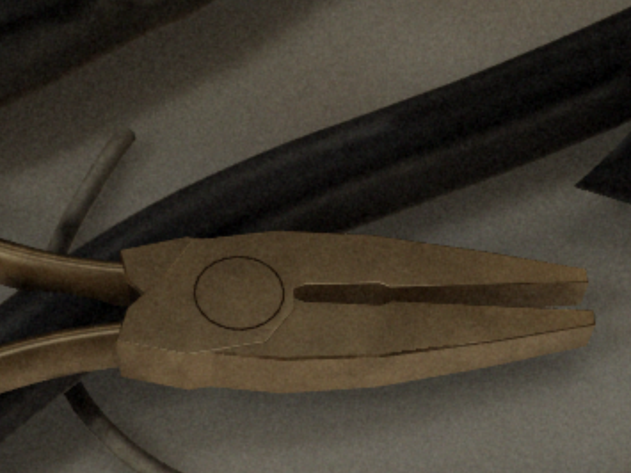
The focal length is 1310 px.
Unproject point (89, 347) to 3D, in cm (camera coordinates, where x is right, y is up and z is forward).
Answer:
(-2.0, -1.0, 12.2)

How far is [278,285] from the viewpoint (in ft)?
0.41

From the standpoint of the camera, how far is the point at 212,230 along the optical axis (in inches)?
5.16

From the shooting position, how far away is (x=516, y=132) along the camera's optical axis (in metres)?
0.14

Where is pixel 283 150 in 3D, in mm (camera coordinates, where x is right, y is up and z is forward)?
(-3, 9, 136)

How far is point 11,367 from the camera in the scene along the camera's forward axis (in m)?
0.12

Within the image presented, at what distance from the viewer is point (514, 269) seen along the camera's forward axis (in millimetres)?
128

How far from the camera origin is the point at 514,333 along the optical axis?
124 mm

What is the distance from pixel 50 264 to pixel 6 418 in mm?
15

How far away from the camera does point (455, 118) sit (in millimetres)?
137

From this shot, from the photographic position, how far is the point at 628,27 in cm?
14.0

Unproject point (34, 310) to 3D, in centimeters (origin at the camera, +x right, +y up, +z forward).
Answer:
(-2.5, -0.7, 12.6)

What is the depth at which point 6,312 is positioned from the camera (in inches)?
5.00
